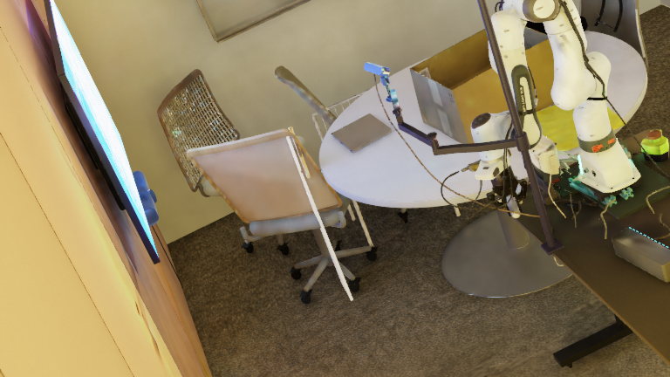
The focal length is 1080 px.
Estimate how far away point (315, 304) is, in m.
4.966
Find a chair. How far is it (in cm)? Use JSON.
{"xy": [256, 196], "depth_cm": 467.1}
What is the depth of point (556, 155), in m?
3.500
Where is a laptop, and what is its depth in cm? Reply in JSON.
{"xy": [346, 136], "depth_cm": 461.1}
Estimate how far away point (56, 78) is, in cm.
382.3
